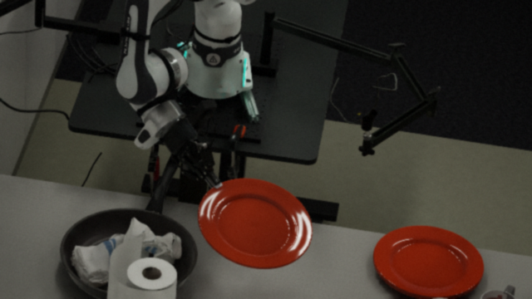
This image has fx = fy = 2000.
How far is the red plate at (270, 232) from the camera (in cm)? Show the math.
Actual span ≈ 25.9 cm
Edge pixels: (198, 223), (311, 223)
Span in the image = 311 - 198 = 113 px
Distance from the camera = focal length * actual span / span in the image = 2000 * 25.9 / 113 = 458.4 cm
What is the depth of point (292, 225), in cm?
447.8
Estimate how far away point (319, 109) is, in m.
4.939
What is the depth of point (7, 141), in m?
6.037
